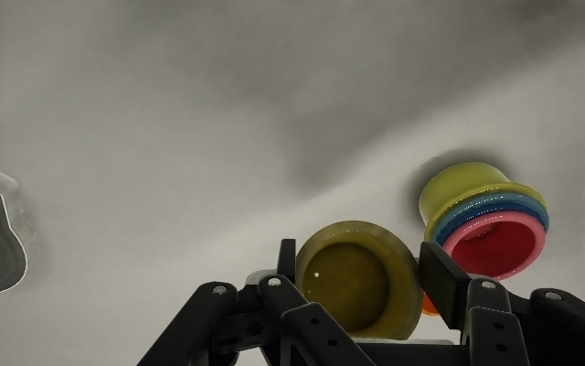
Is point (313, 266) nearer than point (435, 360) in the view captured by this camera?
No

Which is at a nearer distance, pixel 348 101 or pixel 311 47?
pixel 311 47

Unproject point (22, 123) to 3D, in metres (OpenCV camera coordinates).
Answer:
(-0.201, -0.044, 0.249)

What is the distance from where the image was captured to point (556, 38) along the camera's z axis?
0.702 feet

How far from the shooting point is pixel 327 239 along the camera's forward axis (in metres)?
0.17

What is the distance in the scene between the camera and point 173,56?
0.22 meters

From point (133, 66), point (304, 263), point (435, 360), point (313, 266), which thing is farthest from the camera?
point (133, 66)

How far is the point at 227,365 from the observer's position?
10.9 centimetres

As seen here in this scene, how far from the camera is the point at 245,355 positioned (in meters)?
0.43

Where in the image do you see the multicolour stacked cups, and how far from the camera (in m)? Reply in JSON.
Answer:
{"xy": [471, 182], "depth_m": 0.241}

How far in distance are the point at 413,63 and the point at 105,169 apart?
0.810 feet

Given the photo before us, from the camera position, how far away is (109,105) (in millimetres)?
241

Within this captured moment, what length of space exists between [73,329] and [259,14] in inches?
16.36

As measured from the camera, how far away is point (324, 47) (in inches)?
8.56

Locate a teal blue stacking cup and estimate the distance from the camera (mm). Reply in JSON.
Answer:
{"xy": [536, 207], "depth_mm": 223}

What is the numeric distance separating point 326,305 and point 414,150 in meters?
0.14

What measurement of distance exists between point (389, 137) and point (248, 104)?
4.27 inches

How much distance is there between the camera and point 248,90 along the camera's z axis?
0.23m

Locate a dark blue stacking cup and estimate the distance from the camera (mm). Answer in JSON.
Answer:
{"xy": [446, 232], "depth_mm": 231}

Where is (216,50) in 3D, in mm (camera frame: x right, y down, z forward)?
(-50, -86, 219)
